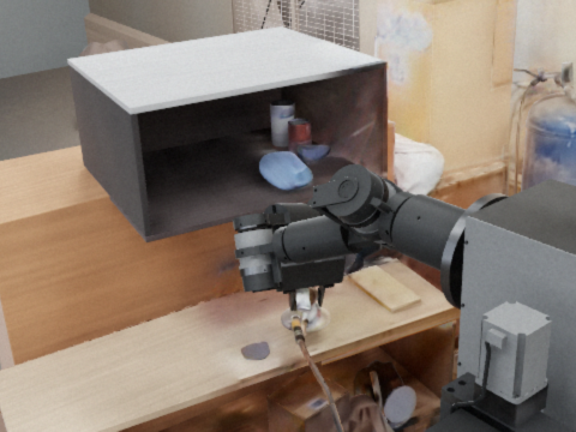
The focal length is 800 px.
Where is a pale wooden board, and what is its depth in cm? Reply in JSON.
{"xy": [365, 277], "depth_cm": 219.6}
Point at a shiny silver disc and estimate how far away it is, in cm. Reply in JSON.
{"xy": [307, 307], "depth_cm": 183.5}
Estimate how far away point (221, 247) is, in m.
2.19
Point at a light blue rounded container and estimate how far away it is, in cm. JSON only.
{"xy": [291, 175], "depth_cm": 191.2}
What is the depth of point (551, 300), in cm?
90.9
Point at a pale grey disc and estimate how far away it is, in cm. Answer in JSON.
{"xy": [407, 401], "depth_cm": 221.1}
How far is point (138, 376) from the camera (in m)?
1.86
